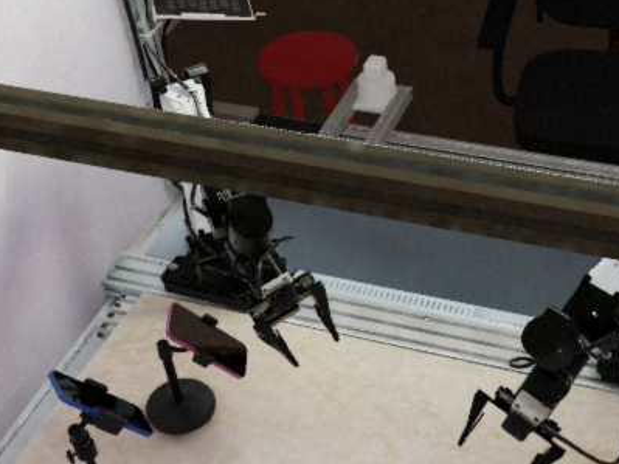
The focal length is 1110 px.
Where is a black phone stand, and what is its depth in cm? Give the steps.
Pixel: (188, 404)
Edge pixels: (159, 385), (215, 396)
Size in the image = sqrt((215 - 159)^2 + (396 - 385)^2) = 57 px
Physical size ≈ 9.8 cm
Distance = focal length * physical size / size in the image = 1110 * 9.8 / 57 = 190.8 cm
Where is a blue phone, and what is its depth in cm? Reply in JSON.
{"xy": [82, 391], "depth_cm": 142.5}
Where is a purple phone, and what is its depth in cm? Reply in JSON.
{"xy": [194, 328], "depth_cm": 167.0}
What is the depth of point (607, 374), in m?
1.80
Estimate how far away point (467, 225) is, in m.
0.62
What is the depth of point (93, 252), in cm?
200.1
